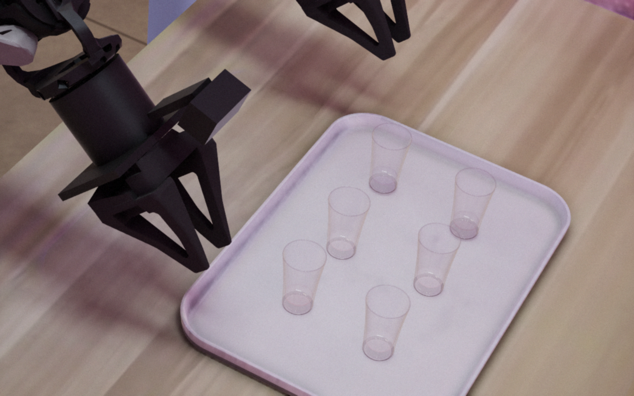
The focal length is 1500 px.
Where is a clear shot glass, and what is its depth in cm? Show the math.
Position in the image: (383, 308)
Edges: (384, 360), (389, 284)
Size in pixels = sqrt((389 - 384)**2 + (360 - 284)**2) = 76 px
Real size ~ 5.9 cm
Distance = focal length * real size / size in pixels = 1500 * 5.9 / 76 = 116.4 cm
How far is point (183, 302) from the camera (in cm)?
112.5
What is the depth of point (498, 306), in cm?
117.6
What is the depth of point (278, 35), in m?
1.399
